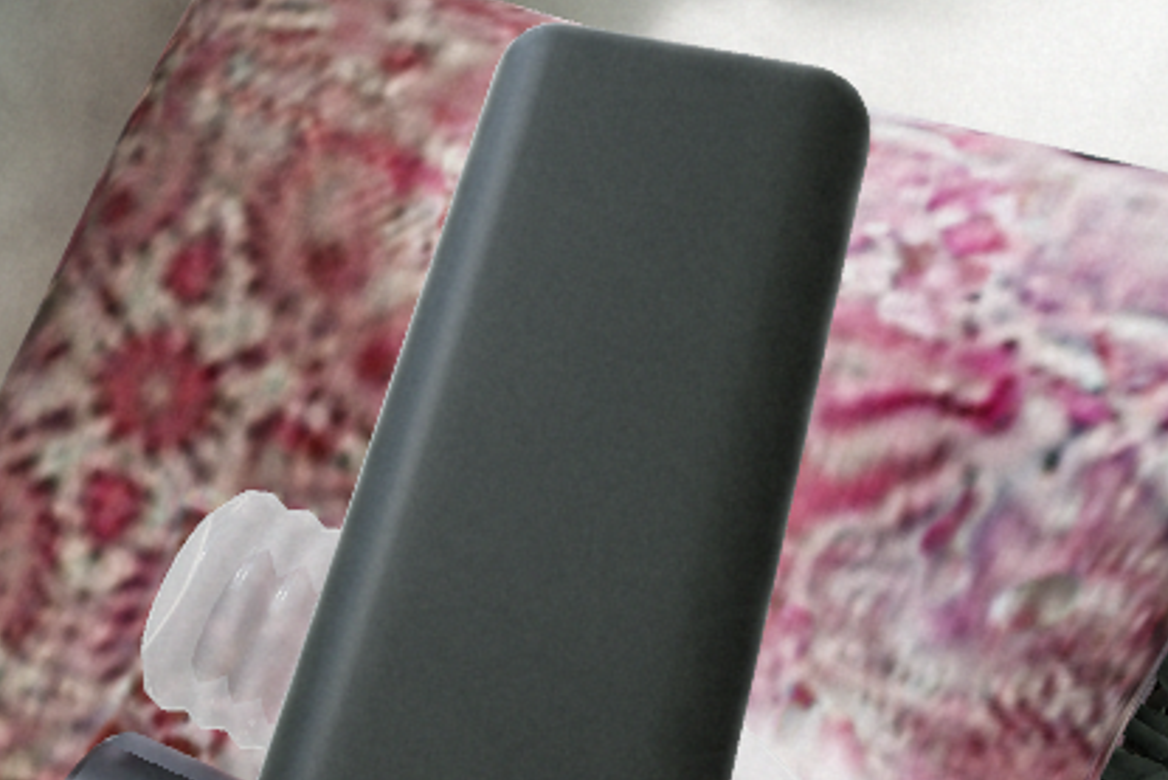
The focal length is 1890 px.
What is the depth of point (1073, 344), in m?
0.457
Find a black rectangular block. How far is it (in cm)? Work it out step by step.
Location: (479, 725)
Edge pixels: (313, 611), (748, 706)
Apparent size = √((748 - 313)² + (706 - 611)²) = 445 px
Actual size ≈ 3.9 cm
Depth = focal length × actual size / apparent size = 1890 × 3.9 / 445 = 16.6 cm
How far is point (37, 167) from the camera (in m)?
0.598
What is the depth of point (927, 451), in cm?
46.2
